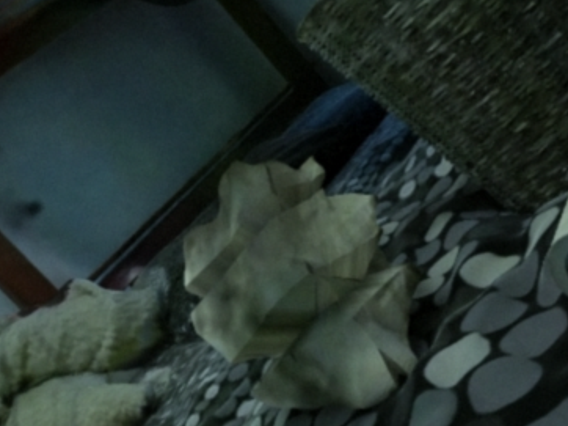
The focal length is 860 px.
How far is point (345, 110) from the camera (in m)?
1.818
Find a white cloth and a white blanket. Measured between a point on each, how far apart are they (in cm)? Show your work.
White cloth: pixel (330, 329), depth ≈ 67.8 cm
White blanket: pixel (60, 417), depth ≈ 120.0 cm
Offset in the image plane ≈ 40.8 cm
Depth offset = 120.0 - 67.8 = 52.2 cm
Total distance = √(offset in the image plane² + depth offset²) = √(40.8² + 52.2²) = 66.3 cm
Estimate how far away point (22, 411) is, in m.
1.278
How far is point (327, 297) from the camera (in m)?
0.729
